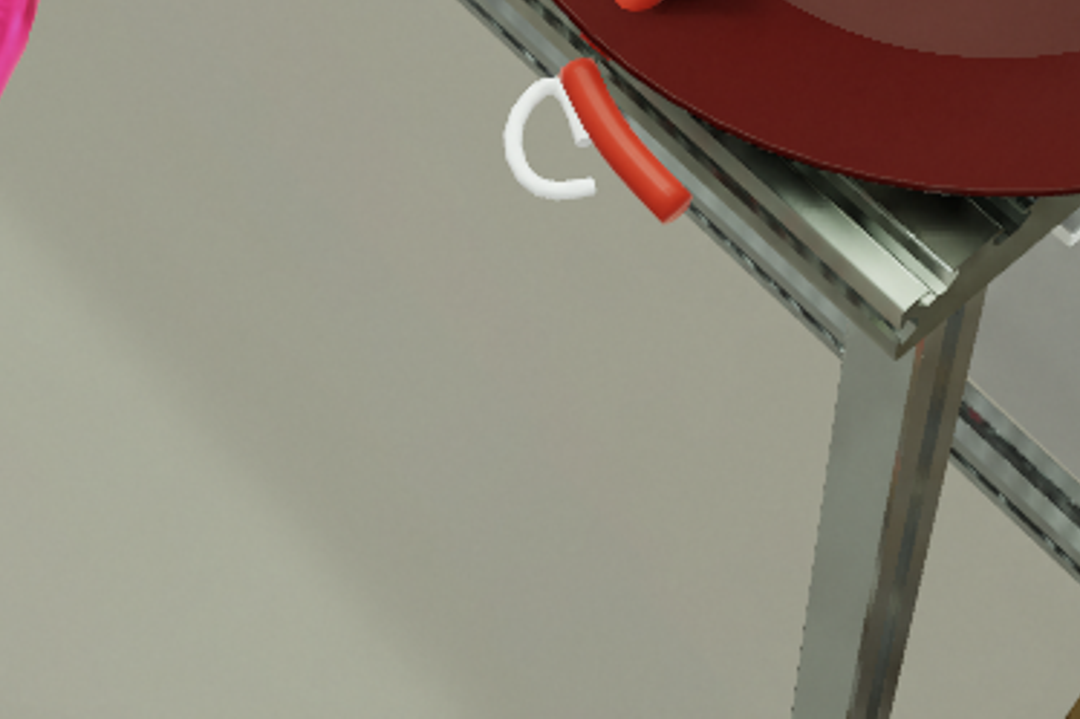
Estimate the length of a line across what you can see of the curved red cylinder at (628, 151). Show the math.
Physical span: about 5.7 cm
Edge pixels: (566, 65), (678, 219)
Span in the image = sqrt((678 - 566)^2 + (219 - 65)^2) = 190 px
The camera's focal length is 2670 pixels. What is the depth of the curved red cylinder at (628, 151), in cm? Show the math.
Depth = focal length * physical span / span in the image = 2670 * 5.7 / 190 = 80.1 cm
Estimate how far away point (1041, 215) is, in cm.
77.6
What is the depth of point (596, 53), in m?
0.814
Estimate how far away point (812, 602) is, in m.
1.006
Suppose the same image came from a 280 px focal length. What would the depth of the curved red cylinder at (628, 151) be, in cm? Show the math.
Depth = focal length * physical span / span in the image = 280 * 5.7 / 190 = 8.4 cm
